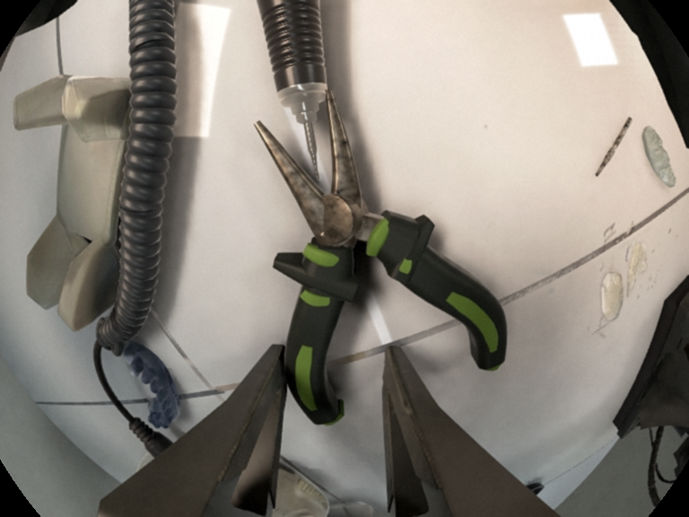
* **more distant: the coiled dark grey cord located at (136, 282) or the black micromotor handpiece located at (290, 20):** the coiled dark grey cord
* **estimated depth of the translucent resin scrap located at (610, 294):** 3.6in
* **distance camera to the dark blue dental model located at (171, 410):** 4.2in
